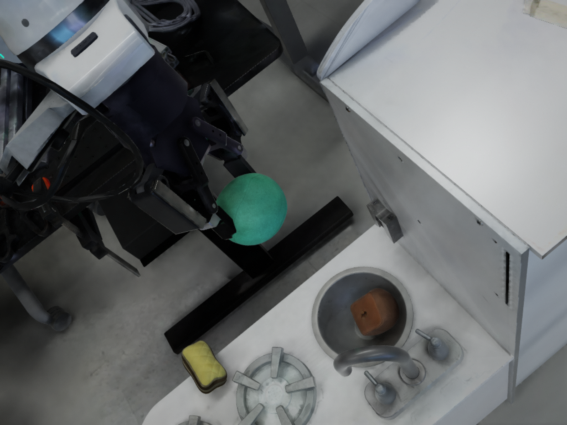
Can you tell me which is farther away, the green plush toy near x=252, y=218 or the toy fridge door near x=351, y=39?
The toy fridge door.
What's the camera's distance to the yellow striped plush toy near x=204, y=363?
0.872 meters.
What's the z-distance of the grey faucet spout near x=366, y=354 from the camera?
0.675 meters.
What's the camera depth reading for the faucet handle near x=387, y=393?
0.758 meters.
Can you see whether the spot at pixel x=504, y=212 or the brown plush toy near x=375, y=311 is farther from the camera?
The brown plush toy near x=375, y=311.
